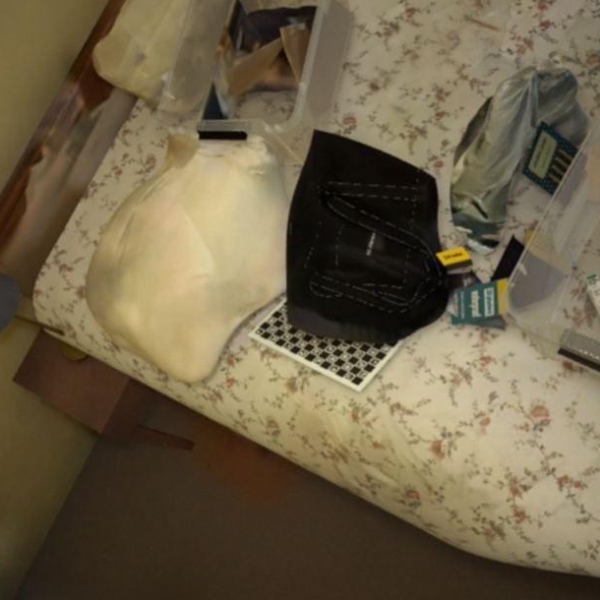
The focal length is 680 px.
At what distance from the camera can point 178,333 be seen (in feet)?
5.150

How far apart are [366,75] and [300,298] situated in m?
0.718

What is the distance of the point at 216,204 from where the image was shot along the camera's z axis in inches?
62.16

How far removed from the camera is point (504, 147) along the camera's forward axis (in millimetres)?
1370

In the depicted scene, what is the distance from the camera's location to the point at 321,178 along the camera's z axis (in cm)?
154.1

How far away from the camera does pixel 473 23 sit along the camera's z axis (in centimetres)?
174.7

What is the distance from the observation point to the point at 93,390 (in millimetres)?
2001

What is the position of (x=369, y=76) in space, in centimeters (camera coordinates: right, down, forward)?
(18.4, -59.3, 181.5)

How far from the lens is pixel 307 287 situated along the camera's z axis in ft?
4.858

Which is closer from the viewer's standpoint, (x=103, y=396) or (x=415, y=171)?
(x=415, y=171)

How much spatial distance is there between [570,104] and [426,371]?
0.646 m

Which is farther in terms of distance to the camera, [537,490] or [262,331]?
[262,331]

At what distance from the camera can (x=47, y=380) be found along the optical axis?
207.0cm

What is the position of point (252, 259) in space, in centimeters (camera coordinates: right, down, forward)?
(-11.1, -9.5, 158.9)

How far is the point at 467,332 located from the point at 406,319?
137mm

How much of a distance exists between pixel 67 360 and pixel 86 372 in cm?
8.4

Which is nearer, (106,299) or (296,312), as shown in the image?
(296,312)
